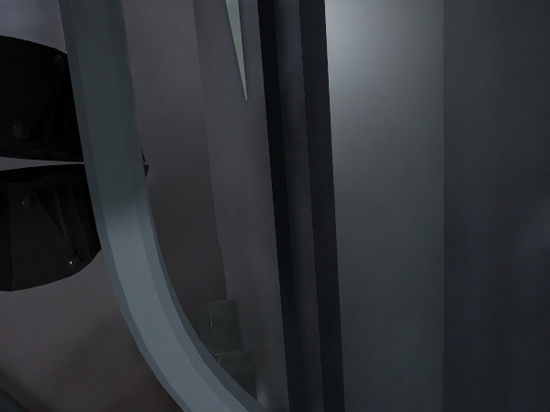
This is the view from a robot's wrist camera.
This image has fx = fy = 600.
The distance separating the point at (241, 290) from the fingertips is 0.07 metres.
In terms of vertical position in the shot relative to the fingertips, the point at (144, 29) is further up.
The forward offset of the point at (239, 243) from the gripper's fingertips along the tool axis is 0.03 metres.
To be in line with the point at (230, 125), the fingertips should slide 0.03 metres right.
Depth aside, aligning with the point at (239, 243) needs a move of 0.03 metres right and 0.03 metres down.
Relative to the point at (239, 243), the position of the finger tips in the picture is higher.
